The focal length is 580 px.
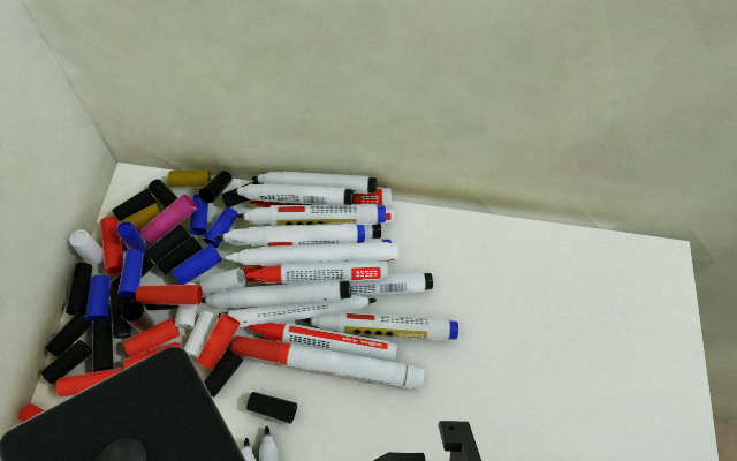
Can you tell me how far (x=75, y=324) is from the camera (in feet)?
1.551

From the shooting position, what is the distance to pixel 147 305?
48.6 centimetres

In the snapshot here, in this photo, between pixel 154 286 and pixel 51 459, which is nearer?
pixel 51 459

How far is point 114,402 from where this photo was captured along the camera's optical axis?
4.96 inches

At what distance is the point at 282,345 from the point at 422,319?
11.8 centimetres

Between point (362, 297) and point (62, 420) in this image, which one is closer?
point (62, 420)

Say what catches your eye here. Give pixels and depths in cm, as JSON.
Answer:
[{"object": "white marker", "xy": [282, 316], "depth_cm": 49.0}, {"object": "black cap", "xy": [101, 361], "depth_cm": 46.1}, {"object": "blue cap", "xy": [135, 272], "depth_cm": 48.0}]

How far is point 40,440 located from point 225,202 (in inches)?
16.64

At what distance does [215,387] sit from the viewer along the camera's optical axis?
1.513 ft

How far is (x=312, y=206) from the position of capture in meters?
0.515

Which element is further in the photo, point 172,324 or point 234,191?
point 234,191

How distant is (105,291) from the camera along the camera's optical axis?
48.9 cm

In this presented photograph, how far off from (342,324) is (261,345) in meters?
0.068

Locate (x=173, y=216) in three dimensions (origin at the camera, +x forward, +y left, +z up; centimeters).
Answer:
(50.9, 17.0, 1.3)

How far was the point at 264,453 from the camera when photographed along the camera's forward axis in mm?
442

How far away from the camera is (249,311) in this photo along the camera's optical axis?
19.23 inches

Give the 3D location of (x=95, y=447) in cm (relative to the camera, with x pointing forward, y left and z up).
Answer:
(12.0, 5.6, -4.4)
